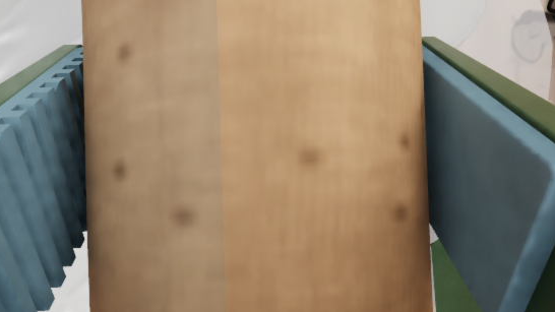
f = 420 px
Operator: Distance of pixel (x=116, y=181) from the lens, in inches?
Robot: 2.0 in
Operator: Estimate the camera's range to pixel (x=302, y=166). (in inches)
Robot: 1.8 in
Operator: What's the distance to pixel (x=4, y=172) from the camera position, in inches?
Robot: 1.8 in
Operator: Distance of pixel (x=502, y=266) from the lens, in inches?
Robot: 1.9 in
